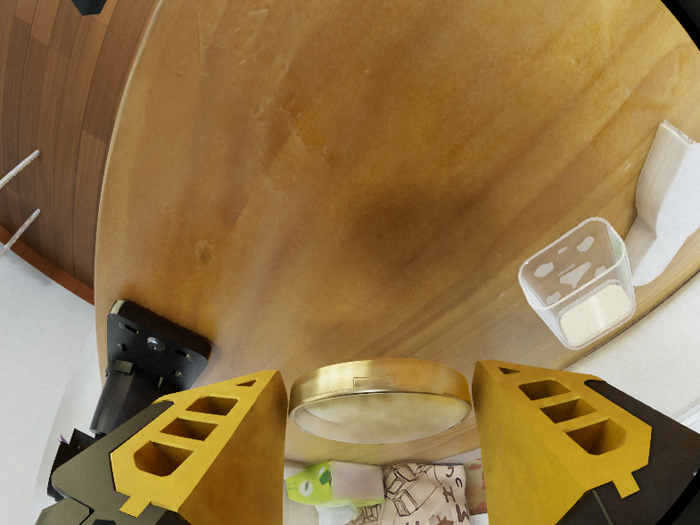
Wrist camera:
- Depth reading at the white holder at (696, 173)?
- 7.6 cm
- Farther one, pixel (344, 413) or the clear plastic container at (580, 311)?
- the clear plastic container at (580, 311)
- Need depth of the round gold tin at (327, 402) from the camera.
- 7.7 cm
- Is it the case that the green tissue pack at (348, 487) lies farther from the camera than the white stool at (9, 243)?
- no
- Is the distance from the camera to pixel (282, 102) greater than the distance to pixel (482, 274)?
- no
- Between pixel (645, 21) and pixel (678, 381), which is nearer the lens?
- pixel (645, 21)
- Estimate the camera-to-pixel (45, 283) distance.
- 118.8 cm
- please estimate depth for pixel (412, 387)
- 7.2 cm
